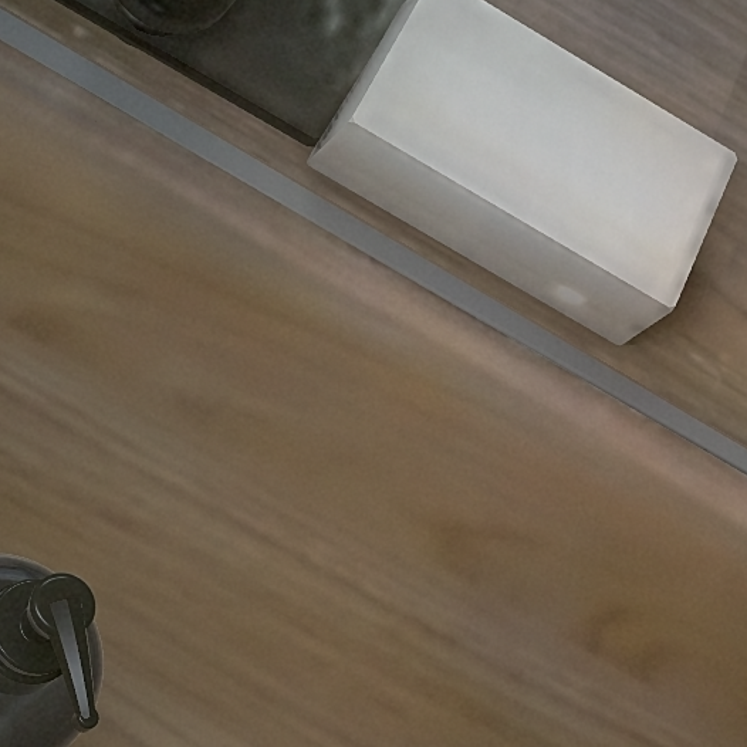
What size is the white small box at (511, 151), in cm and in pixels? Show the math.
Physical size ~ 14.4 cm
Edge pixels: (366, 65), (694, 261)
Size in pixels = sqrt((694 - 366)**2 + (261 - 65)**2) = 382 px
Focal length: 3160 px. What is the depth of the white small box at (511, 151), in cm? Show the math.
Depth = focal length * physical size / size in pixels = 3160 * 14.4 / 382 = 119.1 cm
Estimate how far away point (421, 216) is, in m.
1.19
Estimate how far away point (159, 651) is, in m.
1.06
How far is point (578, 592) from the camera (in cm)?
113.3
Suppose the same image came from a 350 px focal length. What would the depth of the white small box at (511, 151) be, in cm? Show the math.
Depth = focal length * physical size / size in pixels = 350 * 14.4 / 382 = 13.2 cm
